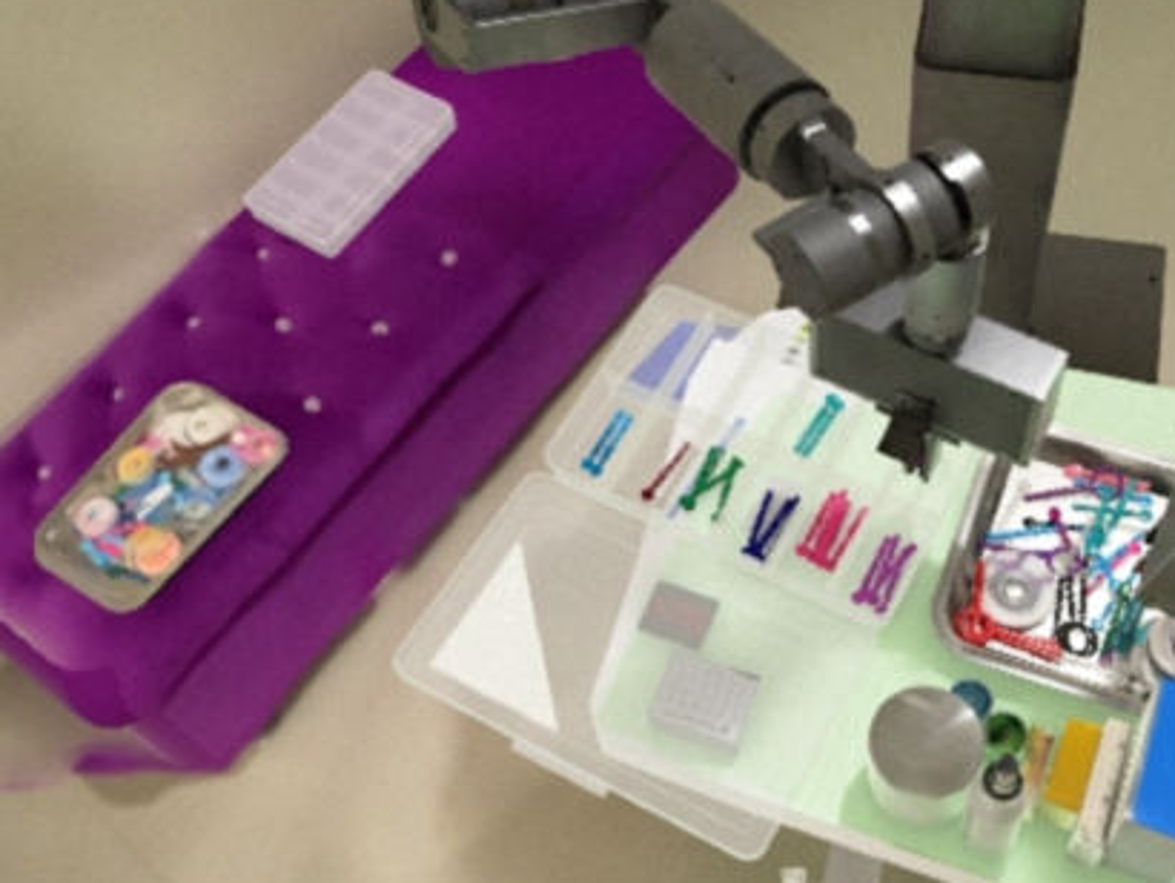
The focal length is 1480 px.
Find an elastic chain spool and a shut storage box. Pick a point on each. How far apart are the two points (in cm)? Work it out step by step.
Elastic chain spool: at (995, 603), depth ≈ 109.3 cm
Shut storage box: at (345, 184), depth ≈ 217.4 cm
Difference across the image ≈ 90.3 cm
Depth difference = 217.4 - 109.3 = 108.1 cm
Straight-line distance = sqrt(difference across the image^2 + depth difference^2) = sqrt(90.3^2 + 108.1^2) = 140.9 cm
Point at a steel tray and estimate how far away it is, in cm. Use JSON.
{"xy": [950, 597], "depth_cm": 108.8}
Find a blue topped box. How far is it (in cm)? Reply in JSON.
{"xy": [1170, 735], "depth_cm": 93.9}
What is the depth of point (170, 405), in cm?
201.3
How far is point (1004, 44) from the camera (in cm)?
133.8
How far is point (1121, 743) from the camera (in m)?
1.004
